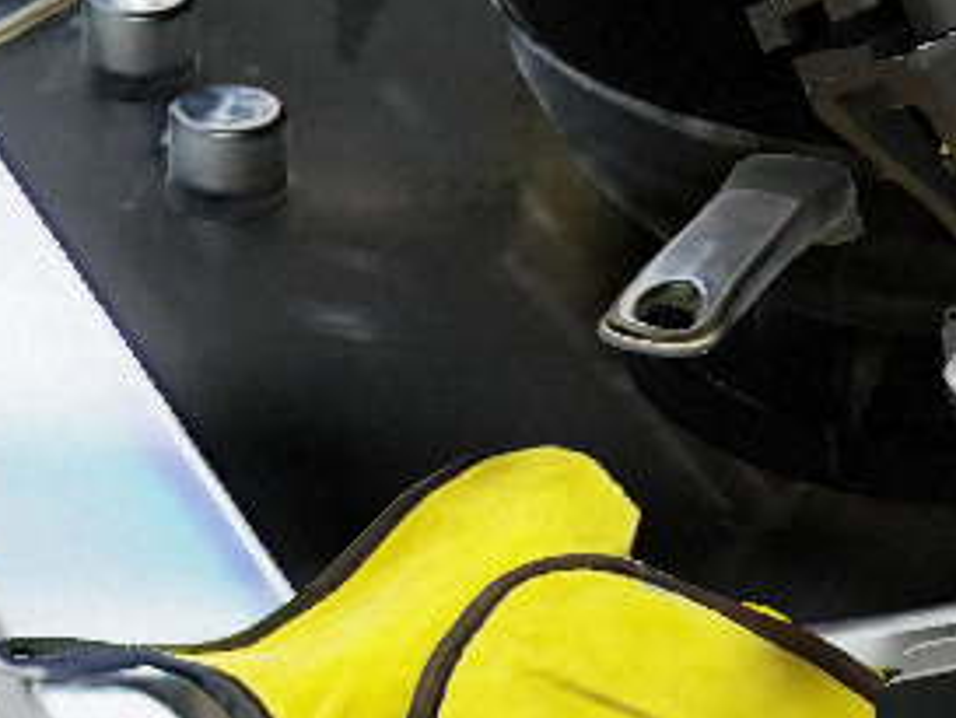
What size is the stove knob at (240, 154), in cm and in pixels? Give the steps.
True span ≈ 4.1 cm
Endpoints: (168, 154), (286, 154)
Span in pixels = 286 - 168 = 118 px
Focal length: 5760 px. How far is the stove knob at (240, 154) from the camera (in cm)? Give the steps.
Depth = focal length * true span / span in pixels = 5760 * 4.1 / 118 = 200.1 cm
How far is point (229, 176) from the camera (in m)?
2.001
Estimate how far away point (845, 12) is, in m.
1.569
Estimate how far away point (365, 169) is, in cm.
205.1
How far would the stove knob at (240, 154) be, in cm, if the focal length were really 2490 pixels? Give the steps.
Depth = focal length * true span / span in pixels = 2490 * 4.1 / 118 = 86.5 cm
